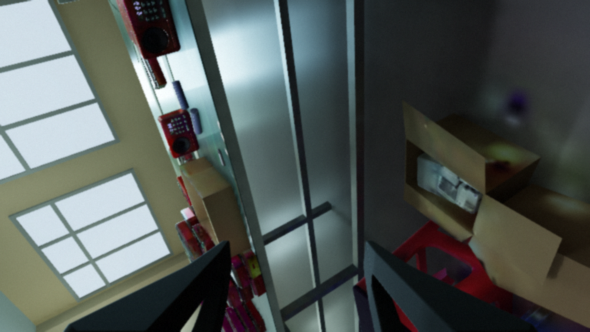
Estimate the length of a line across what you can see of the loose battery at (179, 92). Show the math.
Physical size ~ 6.6 cm
Edges: (175, 80), (185, 109)
Size in pixels = sqrt((185 - 175)**2 + (109 - 80)**2) = 31 px
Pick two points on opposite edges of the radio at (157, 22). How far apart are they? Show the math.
Physical size ~ 7.4 cm
Edges: (131, 30), (173, 18)
Size in pixels = sqrt((173 - 131)**2 + (30 - 18)**2) = 44 px
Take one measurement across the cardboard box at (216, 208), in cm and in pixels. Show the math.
Physical size ~ 26.2 cm
Edges: (198, 158), (233, 255)
Size in pixels = sqrt((233 - 198)**2 + (255 - 158)**2) = 103 px
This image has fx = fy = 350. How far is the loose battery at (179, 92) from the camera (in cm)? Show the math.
Depth = focal length * physical size / size in pixels = 350 * 6.6 / 31 = 74.5 cm
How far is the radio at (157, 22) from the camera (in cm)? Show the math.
Depth = focal length * physical size / size in pixels = 350 * 7.4 / 44 = 58.9 cm
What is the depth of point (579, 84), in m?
0.779
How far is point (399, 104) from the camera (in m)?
1.284
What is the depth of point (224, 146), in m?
0.672
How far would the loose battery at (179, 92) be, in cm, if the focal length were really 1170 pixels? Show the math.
Depth = focal length * physical size / size in pixels = 1170 * 6.6 / 31 = 249.1 cm
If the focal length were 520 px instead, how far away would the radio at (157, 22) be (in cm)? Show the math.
Depth = focal length * physical size / size in pixels = 520 * 7.4 / 44 = 87.5 cm
